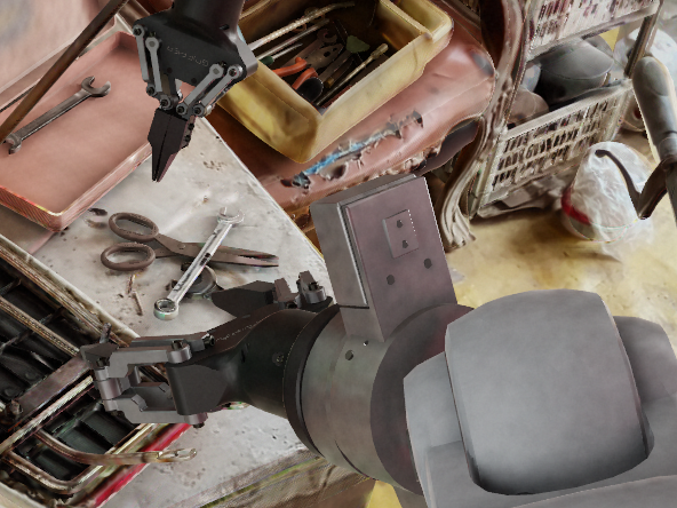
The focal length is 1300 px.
For this photo, is pixel <385, 394> or the silver combination wrench seen at <190, 276> closer to the camera? Pixel <385, 394>.
please estimate depth for pixel <584, 379> 16.4 inches.
quick q: the grey open end wrench seen at <87, 89> under 64 inches from the cam? Write 1 for yes and 0 for no. 1
Please tell me the depth of pixel <532, 325> as seen from the camera. 16.9 inches.
How far does the camera sit from pixel <349, 137>? 65.7 inches.
distance from camera to pixel <275, 185>? 63.4 inches.
Taking depth into account, what's the distance between pixel <584, 379> and pixel <17, 66>? 32.2 inches.
